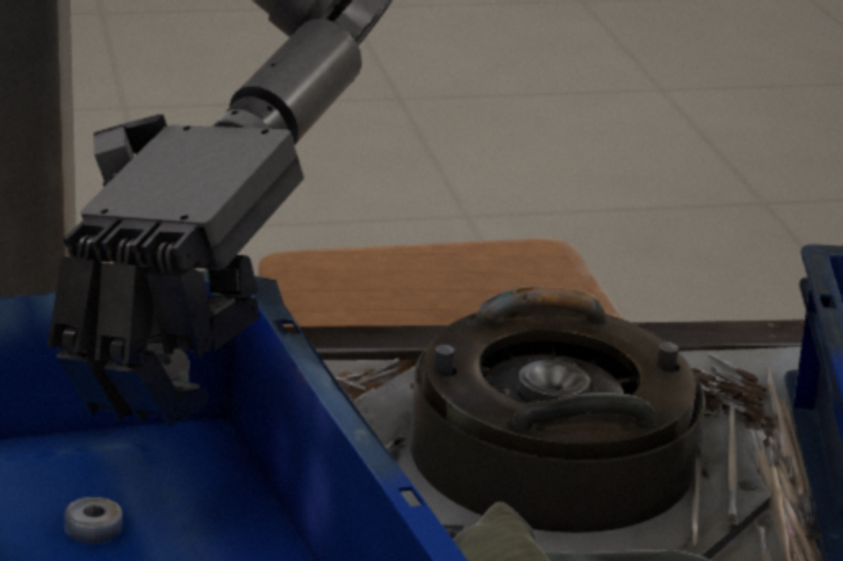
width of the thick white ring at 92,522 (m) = 0.04
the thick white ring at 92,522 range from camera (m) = 1.21
